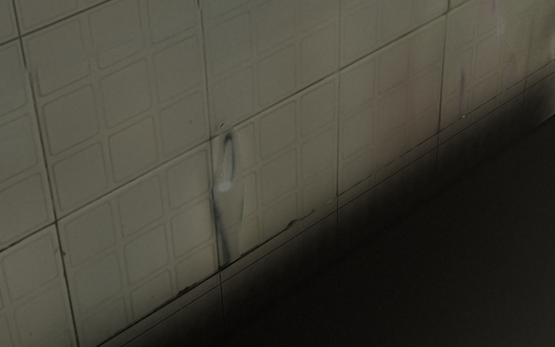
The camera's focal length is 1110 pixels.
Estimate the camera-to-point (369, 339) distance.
1.27 meters.
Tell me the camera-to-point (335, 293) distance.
1.18 meters.
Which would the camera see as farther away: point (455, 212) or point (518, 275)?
Point (518, 275).
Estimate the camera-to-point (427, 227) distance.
1.26 meters.
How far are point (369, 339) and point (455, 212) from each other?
0.18 meters.
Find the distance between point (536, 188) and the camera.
1.42 meters.
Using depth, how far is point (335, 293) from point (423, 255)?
0.15 meters.
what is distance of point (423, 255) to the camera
1.28 meters.
